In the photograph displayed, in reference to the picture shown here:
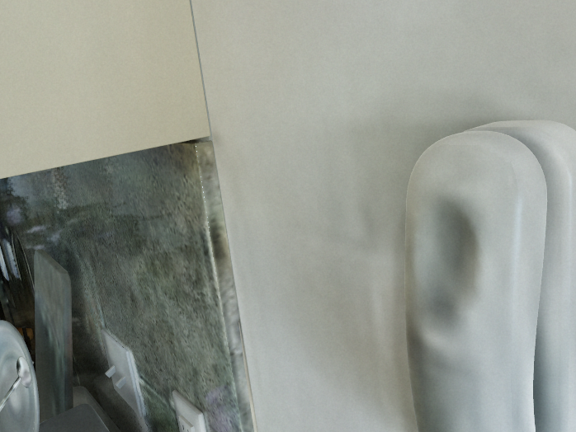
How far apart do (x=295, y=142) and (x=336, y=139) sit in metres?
0.043

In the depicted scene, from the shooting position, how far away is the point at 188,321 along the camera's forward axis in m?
0.577

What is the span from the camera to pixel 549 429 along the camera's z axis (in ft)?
0.830

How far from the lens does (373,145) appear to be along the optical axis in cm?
33.0

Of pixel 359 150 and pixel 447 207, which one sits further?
pixel 359 150

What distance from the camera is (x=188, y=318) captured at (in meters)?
0.575

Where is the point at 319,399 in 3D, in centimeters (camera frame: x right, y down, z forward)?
(2.6, 15.3, 44.7)

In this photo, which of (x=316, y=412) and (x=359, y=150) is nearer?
(x=359, y=150)

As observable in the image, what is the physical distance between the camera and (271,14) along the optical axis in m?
0.371

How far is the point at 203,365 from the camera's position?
1.890 feet

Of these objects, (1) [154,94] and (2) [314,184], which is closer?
(2) [314,184]

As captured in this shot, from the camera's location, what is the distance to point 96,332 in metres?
0.918

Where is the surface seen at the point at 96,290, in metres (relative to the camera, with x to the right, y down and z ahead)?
(-0.309, 0.121, 0.846)

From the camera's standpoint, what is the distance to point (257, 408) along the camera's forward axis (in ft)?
1.781

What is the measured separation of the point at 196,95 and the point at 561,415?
35.3 centimetres

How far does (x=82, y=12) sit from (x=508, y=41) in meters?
0.300

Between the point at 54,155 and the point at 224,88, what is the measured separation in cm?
14.4
